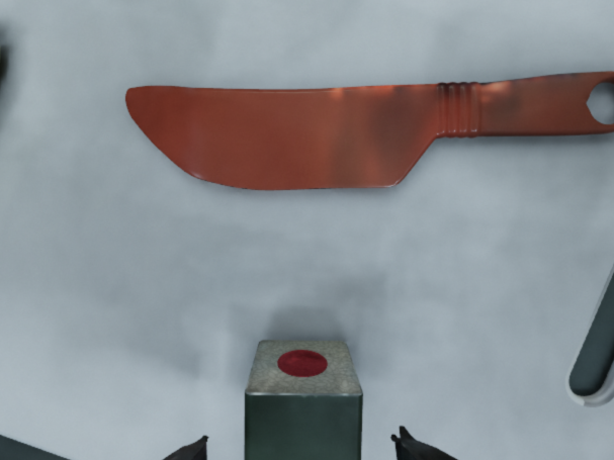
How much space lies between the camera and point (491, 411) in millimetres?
136

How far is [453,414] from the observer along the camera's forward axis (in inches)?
5.33

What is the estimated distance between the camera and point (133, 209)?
0.12 meters

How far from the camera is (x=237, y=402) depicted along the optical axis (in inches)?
5.18

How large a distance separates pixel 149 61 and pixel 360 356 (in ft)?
0.49

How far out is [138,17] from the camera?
0.12m

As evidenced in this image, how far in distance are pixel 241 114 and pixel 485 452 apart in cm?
17.7

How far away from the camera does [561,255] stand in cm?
13.0

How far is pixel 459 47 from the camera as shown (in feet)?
0.40

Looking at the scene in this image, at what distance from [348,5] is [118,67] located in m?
0.10

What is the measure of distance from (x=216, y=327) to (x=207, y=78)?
10.3 cm

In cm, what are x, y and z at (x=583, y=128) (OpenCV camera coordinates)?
(10.7, -4.0, 12.0)

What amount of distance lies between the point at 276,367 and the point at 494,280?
9.6 cm

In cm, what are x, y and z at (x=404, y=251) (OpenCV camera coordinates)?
(4.0, 0.9, 12.8)

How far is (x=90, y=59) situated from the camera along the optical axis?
0.12 m

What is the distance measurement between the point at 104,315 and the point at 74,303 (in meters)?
0.01

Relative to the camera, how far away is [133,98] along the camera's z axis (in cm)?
11.5

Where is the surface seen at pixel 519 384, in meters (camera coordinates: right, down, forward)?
(0.091, 0.066, 0.135)
